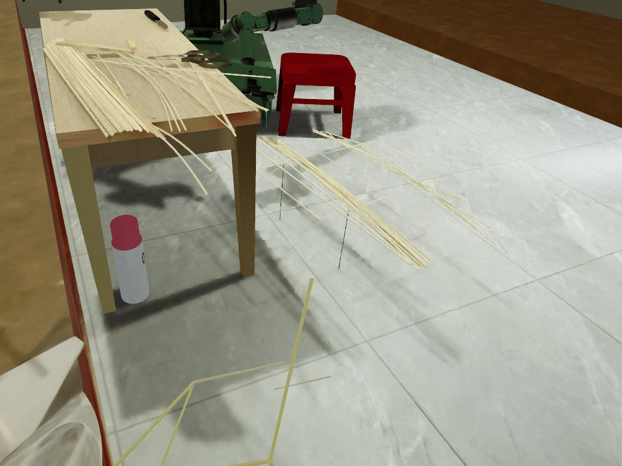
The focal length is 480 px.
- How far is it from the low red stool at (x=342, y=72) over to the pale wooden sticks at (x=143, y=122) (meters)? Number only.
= 1.127
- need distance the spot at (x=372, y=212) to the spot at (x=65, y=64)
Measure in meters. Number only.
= 0.720
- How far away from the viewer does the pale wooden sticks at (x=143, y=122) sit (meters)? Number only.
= 0.747
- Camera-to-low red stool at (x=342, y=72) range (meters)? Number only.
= 1.729
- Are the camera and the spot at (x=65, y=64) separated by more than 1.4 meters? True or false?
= false
